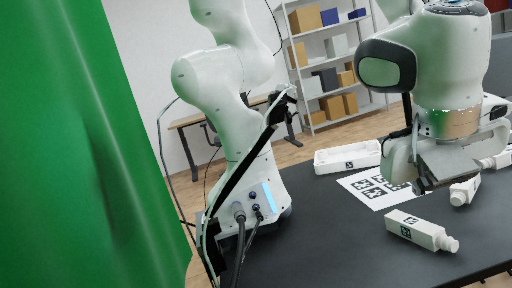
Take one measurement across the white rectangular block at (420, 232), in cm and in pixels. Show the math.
Real span ≈ 4.3 cm
Endpoints: (416, 243), (425, 221)
Span in the image = sqrt((425 - 416)^2 + (243 - 221)^2) = 24 px
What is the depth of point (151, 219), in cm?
156.9
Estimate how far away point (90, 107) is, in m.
1.197
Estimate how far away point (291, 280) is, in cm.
52.0
